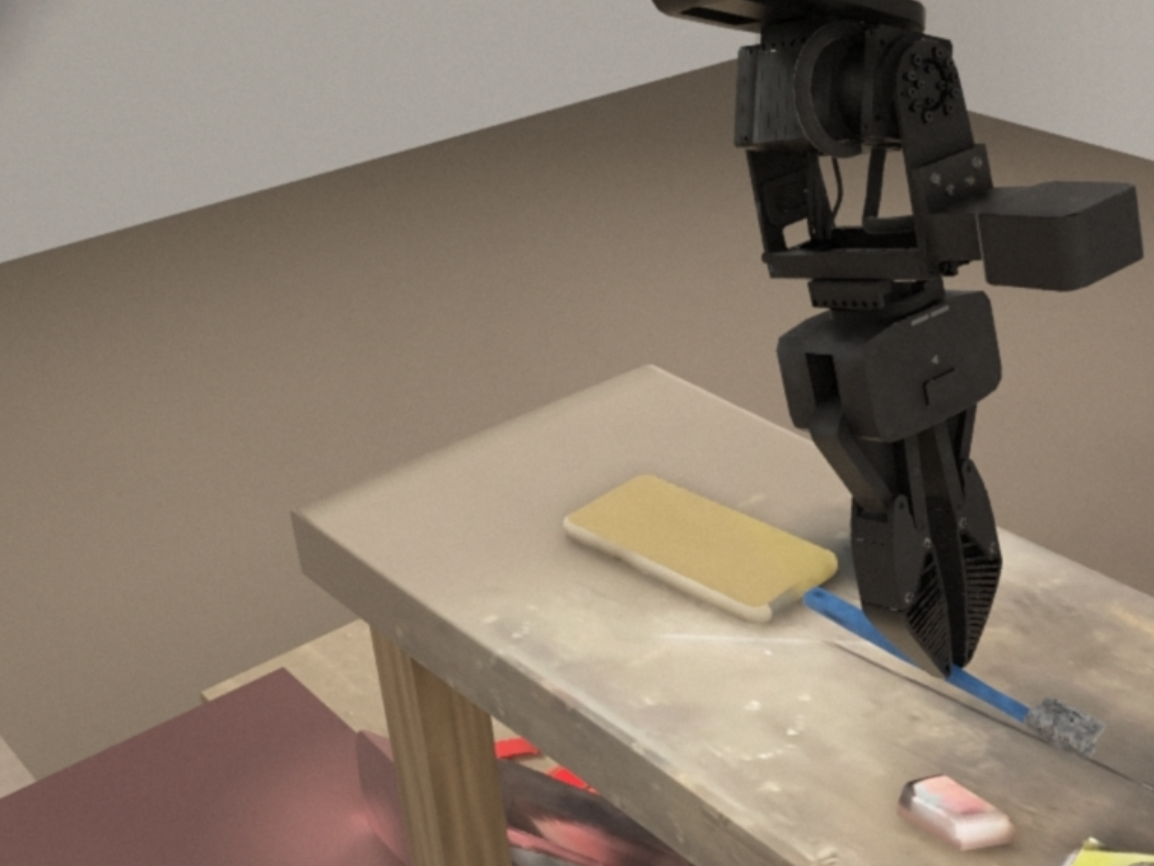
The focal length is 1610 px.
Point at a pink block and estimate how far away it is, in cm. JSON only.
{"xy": [941, 804], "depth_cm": 69.2}
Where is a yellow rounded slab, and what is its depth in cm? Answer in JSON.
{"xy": [685, 526], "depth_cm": 90.4}
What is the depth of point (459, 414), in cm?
250.5
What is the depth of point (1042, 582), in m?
0.862
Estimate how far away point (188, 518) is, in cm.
225.7
